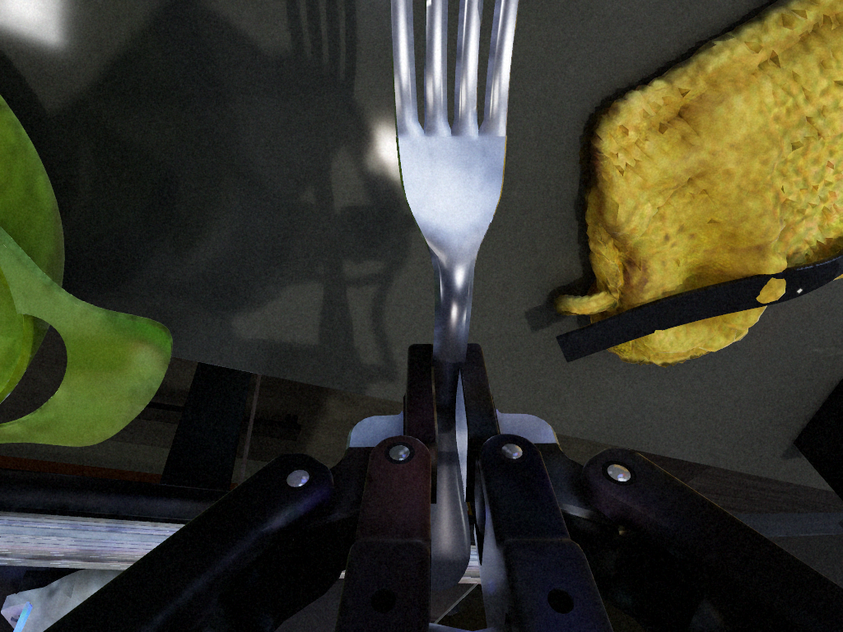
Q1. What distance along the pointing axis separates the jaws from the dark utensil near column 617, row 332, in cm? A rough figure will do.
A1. 11

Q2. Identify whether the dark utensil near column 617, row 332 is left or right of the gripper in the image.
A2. right

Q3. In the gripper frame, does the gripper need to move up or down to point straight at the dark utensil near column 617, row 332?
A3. down

